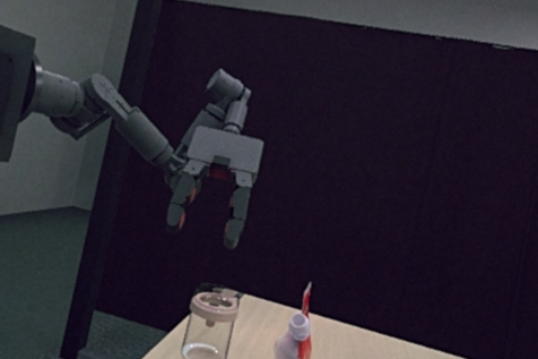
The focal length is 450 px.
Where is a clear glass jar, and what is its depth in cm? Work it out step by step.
Pixel: (207, 300)
Edge pixels: (187, 321), (232, 331)
Span in pixels = sqrt((232 - 187)^2 + (331 - 321)^2) = 46 px
Real span: about 7.3 cm
Depth = focal length * real span / span in pixels = 450 * 7.3 / 46 = 71.4 cm
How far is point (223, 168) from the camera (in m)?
1.052
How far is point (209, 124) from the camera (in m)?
1.227
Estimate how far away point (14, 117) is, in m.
0.837
